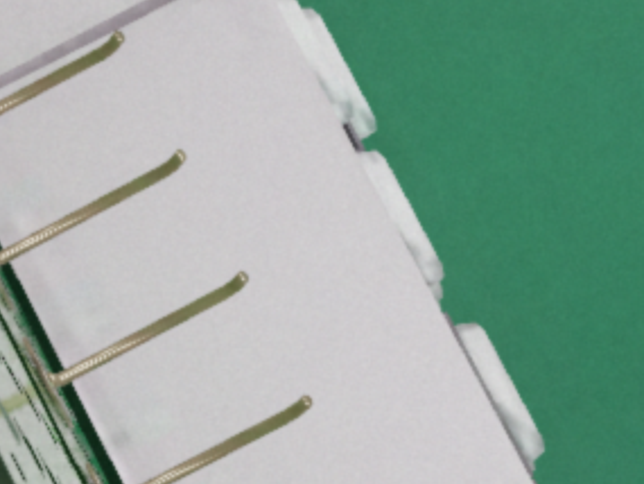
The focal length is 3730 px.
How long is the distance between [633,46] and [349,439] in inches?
13.36

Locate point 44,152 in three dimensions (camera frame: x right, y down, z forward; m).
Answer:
(-0.114, -0.037, 1.533)

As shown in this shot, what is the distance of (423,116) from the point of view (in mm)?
1760

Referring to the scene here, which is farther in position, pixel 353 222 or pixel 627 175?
pixel 627 175

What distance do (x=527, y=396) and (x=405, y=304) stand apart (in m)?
0.228

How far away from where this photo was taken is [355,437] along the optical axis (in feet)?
4.938

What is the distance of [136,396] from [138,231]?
2.69 inches

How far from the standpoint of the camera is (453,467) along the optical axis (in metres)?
1.502

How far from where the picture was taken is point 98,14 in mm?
1544

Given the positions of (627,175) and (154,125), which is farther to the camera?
(627,175)

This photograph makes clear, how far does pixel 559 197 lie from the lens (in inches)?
68.88

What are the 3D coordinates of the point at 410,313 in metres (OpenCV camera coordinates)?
(0.036, 0.029, 1.515)

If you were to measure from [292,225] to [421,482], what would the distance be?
4.66 inches

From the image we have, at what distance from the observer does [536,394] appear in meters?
1.731

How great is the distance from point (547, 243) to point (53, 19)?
310mm

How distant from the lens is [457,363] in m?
1.510

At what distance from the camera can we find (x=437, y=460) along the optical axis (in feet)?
4.929

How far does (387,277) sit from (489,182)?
0.798 ft

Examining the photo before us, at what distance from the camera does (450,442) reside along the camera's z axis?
4.933 ft

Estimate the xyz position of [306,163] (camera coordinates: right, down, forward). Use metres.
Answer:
(-0.006, -0.032, 1.529)
